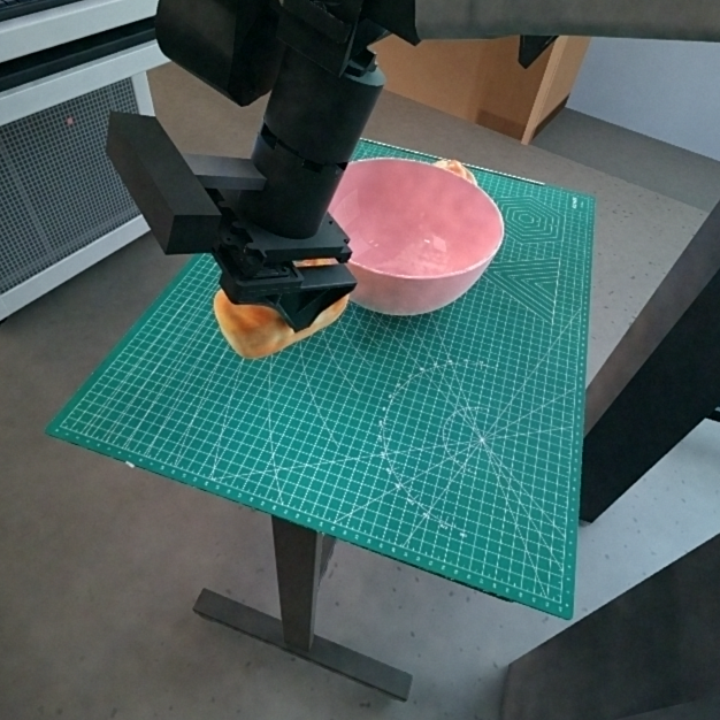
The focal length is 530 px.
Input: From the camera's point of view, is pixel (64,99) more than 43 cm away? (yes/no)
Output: yes
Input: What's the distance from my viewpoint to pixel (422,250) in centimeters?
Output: 61.9 cm
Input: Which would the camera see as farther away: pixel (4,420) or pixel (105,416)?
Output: pixel (4,420)
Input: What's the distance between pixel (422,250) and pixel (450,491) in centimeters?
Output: 29.8 cm
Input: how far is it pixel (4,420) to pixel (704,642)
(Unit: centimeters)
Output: 141.0 cm
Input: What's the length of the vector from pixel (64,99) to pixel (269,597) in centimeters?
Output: 103.1 cm
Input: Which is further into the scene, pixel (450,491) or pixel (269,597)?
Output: pixel (269,597)
